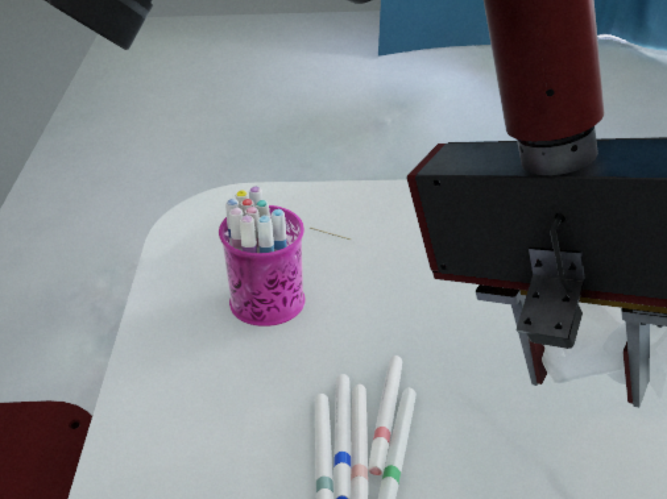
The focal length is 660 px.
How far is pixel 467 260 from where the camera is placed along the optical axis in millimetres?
388

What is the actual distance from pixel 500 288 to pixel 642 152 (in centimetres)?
11.5

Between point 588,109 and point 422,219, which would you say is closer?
point 588,109

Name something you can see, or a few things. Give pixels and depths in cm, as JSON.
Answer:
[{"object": "magenta marker holder", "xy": [256, 278], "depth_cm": 64.6}, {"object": "white marker", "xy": [378, 453], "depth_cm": 55.3}]

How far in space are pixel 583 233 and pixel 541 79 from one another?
84mm

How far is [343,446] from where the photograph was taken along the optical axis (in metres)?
0.557

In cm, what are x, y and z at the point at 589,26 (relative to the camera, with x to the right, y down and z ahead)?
(11.3, -9.8, 29.4)

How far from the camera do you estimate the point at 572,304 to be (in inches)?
13.55

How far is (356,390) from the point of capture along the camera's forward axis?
606mm

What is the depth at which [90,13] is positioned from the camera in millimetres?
467

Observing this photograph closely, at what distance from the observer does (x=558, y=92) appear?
302 mm

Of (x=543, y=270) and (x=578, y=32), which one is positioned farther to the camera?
(x=543, y=270)

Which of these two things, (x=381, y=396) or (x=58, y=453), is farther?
(x=58, y=453)

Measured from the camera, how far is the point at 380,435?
1.859ft

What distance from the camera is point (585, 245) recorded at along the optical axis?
33.9 cm

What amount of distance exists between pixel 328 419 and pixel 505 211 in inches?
11.97

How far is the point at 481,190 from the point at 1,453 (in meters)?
0.580

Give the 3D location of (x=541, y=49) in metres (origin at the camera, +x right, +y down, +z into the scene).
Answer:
(0.091, -0.088, 0.293)
